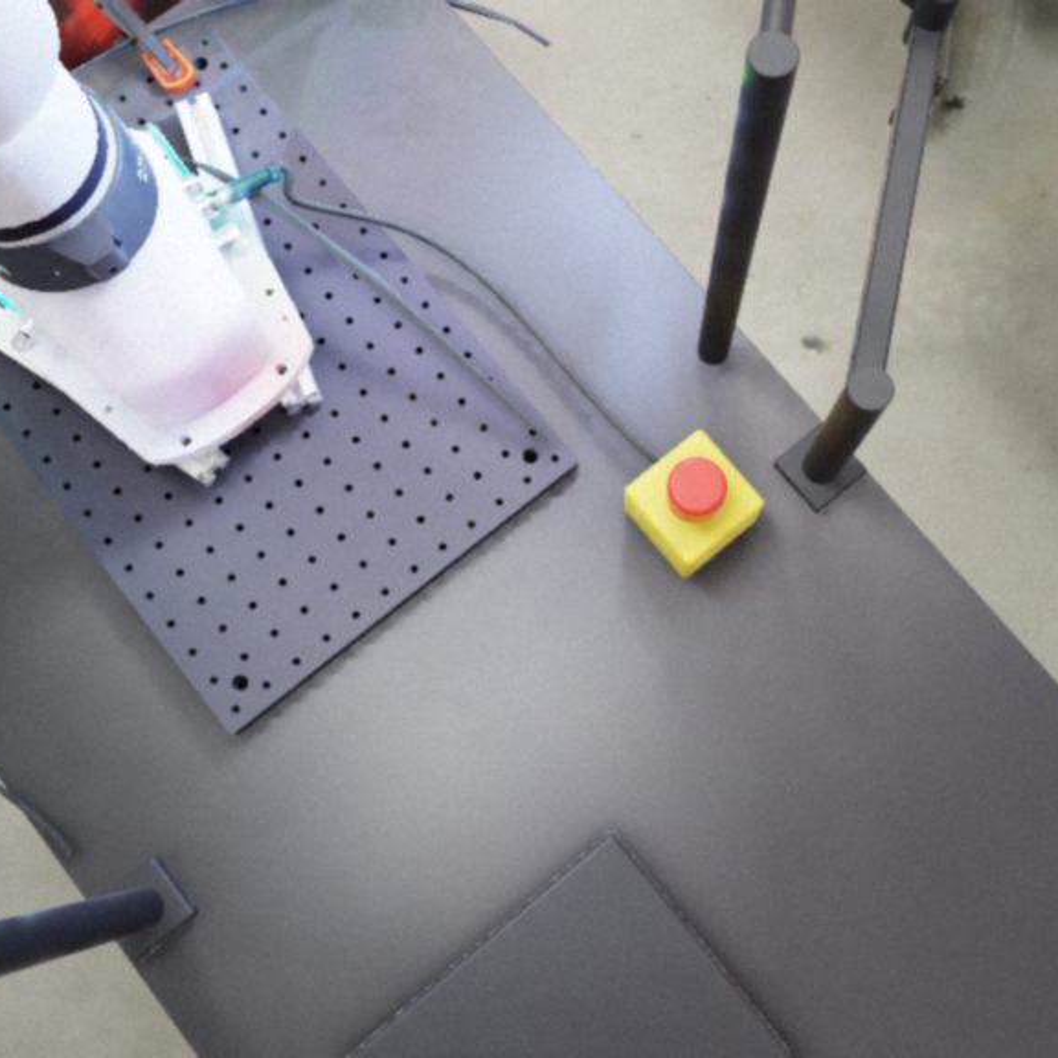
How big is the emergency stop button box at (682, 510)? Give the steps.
True size ≈ 7.8 cm
Opposite edges: (650, 538), (734, 467)
Size in the image = sqrt((734 - 650)^2 + (538 - 467)^2) = 110 px
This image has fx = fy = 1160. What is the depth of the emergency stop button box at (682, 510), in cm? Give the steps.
Distance from the camera = focal length * true size / size in the image = 1160 * 7.8 / 110 = 82.3 cm
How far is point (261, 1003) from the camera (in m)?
0.764
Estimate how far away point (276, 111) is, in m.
0.888
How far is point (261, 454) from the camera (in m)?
0.830
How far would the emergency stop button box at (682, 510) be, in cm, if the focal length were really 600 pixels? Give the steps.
Distance from the camera = focal length * true size / size in the image = 600 * 7.8 / 110 = 42.5 cm
